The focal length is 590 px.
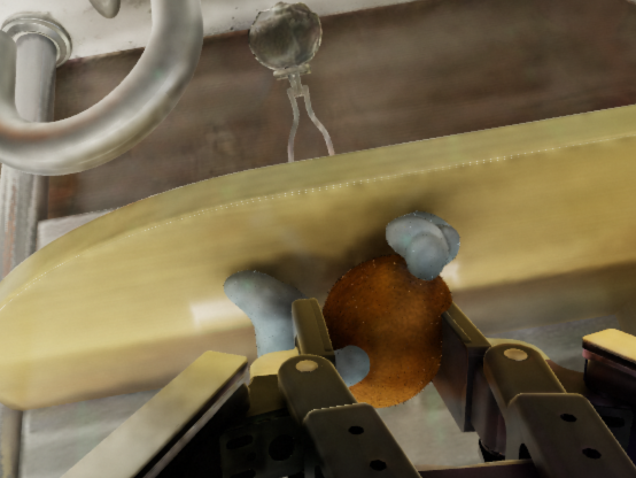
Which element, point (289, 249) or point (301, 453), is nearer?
point (301, 453)

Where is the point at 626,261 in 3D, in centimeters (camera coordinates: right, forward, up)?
(10.7, 21.5, -0.8)

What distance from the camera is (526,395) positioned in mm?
103

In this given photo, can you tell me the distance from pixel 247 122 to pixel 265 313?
0.734ft

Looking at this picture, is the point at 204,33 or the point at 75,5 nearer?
the point at 75,5

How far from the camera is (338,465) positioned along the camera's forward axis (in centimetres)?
8.5

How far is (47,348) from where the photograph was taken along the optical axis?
0.195m

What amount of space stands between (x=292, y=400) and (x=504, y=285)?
0.420 ft

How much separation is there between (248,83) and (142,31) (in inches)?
3.15

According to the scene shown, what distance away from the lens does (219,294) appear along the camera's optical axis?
18.1 centimetres

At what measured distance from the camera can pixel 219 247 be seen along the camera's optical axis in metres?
0.156

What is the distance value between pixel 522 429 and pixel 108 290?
0.382 feet

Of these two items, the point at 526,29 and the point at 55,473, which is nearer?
the point at 55,473

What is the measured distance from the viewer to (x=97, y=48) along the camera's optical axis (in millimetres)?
388

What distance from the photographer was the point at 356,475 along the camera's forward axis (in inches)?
3.25

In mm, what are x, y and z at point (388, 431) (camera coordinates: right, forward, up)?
(11, 93, -30)

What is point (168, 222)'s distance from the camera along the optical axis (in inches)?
5.56

